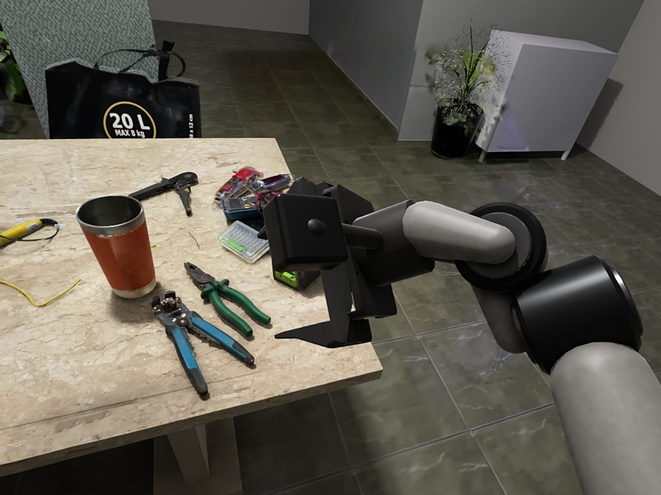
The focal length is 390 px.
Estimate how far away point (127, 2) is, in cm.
122.6
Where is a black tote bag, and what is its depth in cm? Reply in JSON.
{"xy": [104, 114], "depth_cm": 129.2}
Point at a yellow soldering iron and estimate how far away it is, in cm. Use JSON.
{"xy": [34, 225], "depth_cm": 75.4}
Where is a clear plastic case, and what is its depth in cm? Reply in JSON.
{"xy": [253, 246], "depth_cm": 78.4}
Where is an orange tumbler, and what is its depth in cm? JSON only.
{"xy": [129, 257], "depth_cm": 61.3}
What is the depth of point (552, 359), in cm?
23.2
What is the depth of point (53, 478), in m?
1.076
